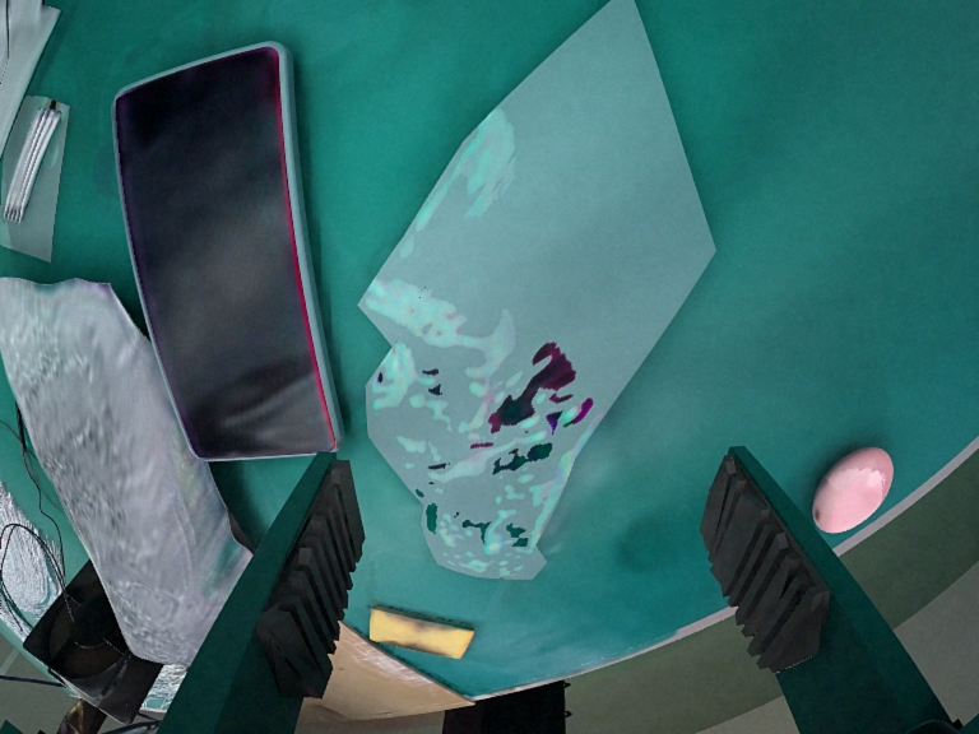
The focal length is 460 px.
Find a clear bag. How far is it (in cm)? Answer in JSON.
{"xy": [532, 302], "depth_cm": 14.8}
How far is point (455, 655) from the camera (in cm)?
25.9
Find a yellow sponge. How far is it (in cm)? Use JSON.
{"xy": [423, 631], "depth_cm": 24.7}
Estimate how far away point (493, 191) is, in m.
0.136
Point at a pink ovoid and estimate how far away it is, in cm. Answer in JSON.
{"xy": [853, 486], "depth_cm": 16.2}
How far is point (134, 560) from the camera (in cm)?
17.1
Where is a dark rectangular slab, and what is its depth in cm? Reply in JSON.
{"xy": [269, 403], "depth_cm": 16.8}
